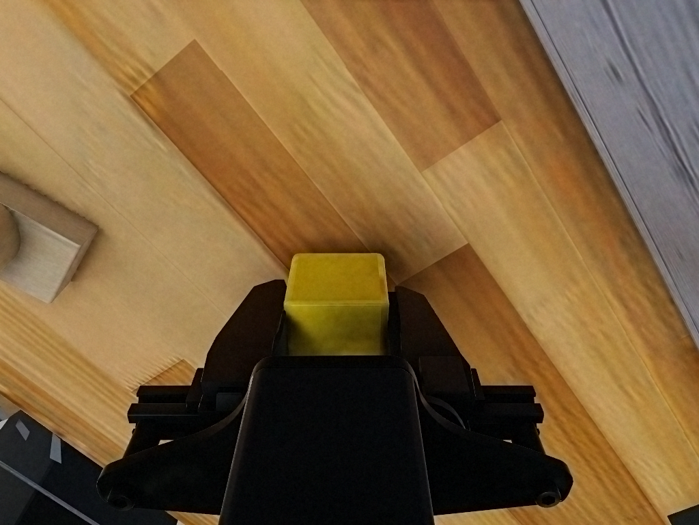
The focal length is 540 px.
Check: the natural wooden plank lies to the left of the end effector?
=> Yes
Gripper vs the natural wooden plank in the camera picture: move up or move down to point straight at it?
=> Up
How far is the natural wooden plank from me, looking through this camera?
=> About 17.5 centimeters
